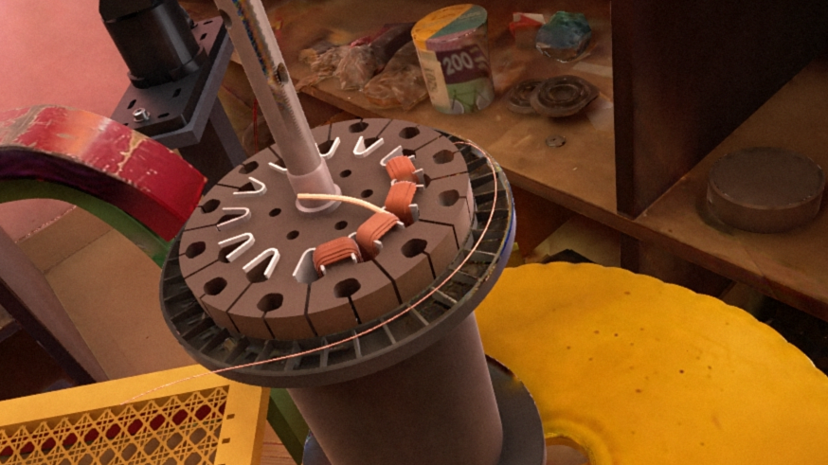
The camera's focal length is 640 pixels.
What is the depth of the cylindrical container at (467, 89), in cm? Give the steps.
Real span ≈ 7.6 cm
Opposite edges: (426, 85), (490, 68)
Apparent span = √((490 - 426)² + (85 - 68)²) = 66 px
Distance = focal length × real span / apparent span = 640 × 7.6 / 66 = 73.7 cm
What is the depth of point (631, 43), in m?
0.45
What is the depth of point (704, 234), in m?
0.53
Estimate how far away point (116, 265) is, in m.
1.46
